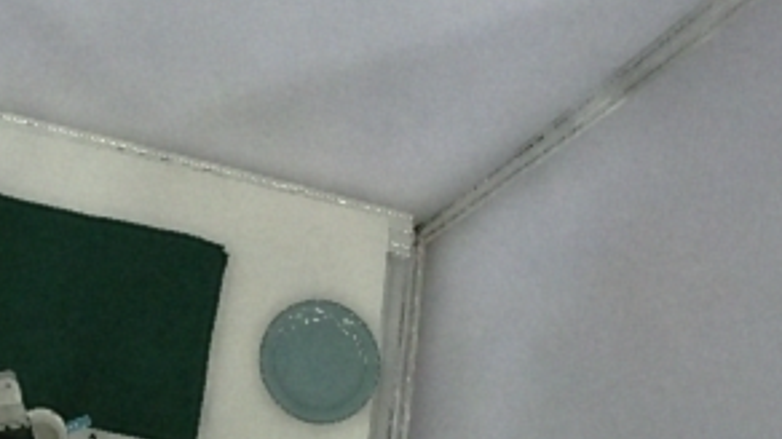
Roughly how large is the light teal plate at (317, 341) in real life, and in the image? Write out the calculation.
True span ≈ 22.0 cm
Opposite edges: (320, 300), (320, 424)
Span in the image = 424 - 300 = 124 px
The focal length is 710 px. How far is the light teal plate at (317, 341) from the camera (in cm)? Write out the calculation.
Depth = focal length · true span / span in the image = 710 · 22.0 / 124 = 126.0 cm
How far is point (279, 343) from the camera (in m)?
1.218
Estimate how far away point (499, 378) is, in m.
1.038
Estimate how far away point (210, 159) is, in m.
1.315
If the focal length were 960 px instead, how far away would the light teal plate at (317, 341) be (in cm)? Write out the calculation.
Depth = focal length · true span / span in the image = 960 · 22.0 / 124 = 170.3 cm
